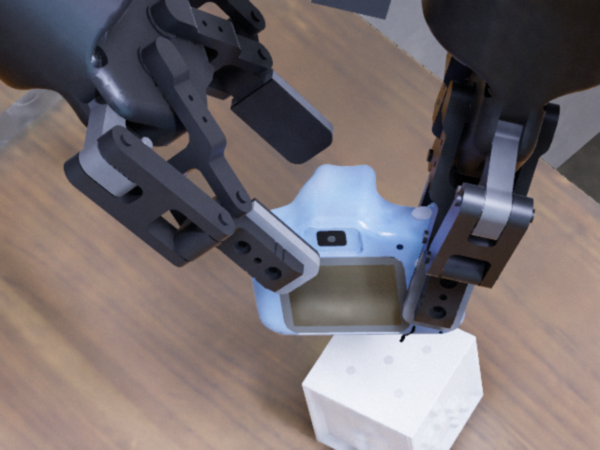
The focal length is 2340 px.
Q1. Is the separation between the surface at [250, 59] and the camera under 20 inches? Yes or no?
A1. No

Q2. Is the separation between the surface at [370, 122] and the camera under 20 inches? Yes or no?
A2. No

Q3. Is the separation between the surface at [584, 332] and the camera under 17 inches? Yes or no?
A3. No

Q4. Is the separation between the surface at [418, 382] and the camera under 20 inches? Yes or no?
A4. No

